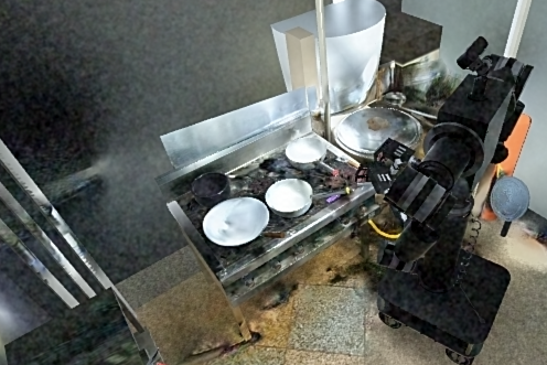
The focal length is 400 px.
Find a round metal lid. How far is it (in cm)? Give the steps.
Pixel: (367, 138)
Endpoints: (339, 138), (415, 122)
Apparent size = sqrt((415 - 339)^2 + (138 - 122)^2) = 78 px
Physical size: about 51.1 cm
Distance from the camera = focal length * physical size / apparent size = 400 * 51.1 / 78 = 262.1 cm
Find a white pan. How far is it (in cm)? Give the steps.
Pixel: (235, 227)
Endpoints: (203, 226), (269, 216)
Apparent size = sqrt((269 - 203)^2 + (226 - 216)^2) = 67 px
Physical size: about 32.5 cm
Distance from the camera = focal length * physical size / apparent size = 400 * 32.5 / 67 = 194.0 cm
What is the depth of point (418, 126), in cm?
261.7
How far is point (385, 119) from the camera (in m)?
2.60
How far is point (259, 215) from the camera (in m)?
2.04
